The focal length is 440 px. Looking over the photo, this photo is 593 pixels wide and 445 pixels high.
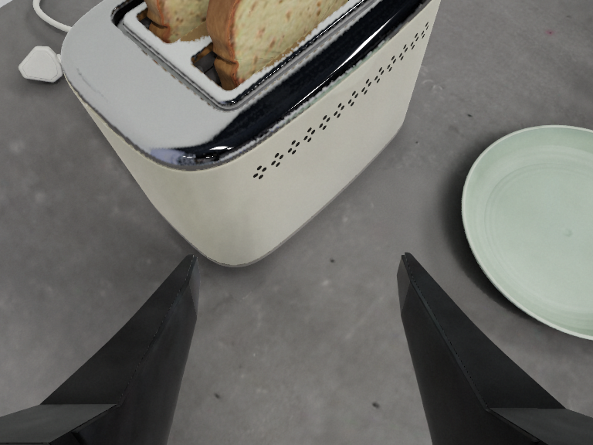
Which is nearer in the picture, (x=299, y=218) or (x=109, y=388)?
(x=109, y=388)

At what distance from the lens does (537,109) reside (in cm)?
45.5

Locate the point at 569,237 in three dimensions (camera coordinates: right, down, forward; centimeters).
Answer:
(23.9, 1.3, 38.8)

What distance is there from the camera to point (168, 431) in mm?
120

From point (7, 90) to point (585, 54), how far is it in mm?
635

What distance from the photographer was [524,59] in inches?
19.05

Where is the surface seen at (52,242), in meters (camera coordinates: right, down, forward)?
(-0.224, 0.018, 0.403)

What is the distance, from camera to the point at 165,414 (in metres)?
0.12

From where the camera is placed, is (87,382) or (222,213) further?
(222,213)

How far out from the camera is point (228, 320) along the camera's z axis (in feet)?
1.21

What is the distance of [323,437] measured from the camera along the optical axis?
33.0 cm

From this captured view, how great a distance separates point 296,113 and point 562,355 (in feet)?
0.95

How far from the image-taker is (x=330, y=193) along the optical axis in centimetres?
37.6

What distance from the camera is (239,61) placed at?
0.848ft

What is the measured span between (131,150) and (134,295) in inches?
7.03

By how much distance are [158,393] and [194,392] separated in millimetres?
256

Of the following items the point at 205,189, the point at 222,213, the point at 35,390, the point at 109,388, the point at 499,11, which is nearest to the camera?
the point at 109,388

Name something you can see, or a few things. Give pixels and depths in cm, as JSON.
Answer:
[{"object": "beige toaster", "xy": [344, 100], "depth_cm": 27.5}, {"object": "white power cord", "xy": [42, 62], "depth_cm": 46.4}, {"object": "green plate", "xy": [568, 218], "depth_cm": 39.6}]
